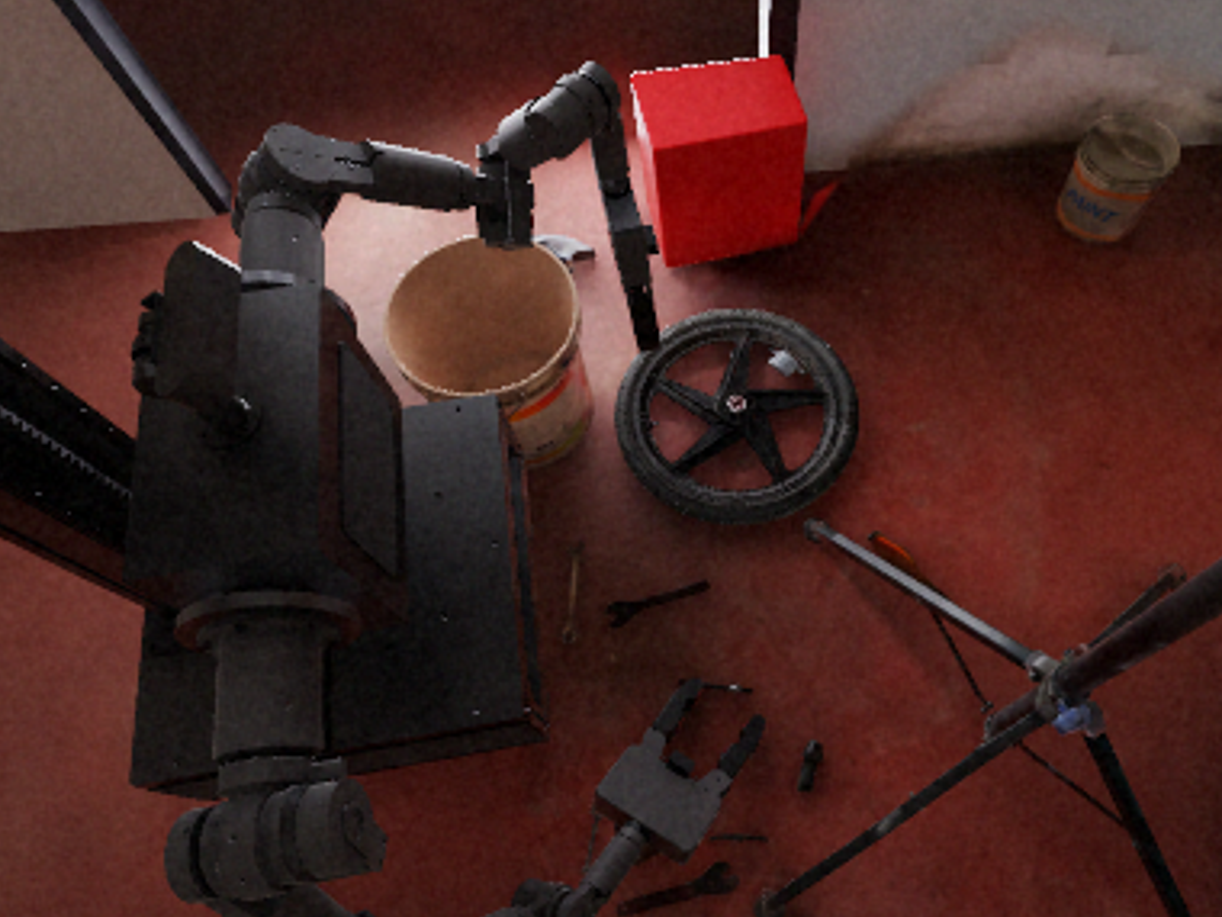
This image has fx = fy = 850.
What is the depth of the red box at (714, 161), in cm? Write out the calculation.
Physical size ≈ 32.7 cm
Edge pixels: (643, 171), (806, 150)
Size in pixels = √((806 − 643)² + (171 − 150)²) = 164 px
Distance = focal length × physical size ÷ size in pixels = 850 × 32.7 ÷ 164 = 169.5 cm
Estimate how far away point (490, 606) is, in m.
1.195
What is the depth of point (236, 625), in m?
0.807
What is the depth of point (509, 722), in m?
1.150
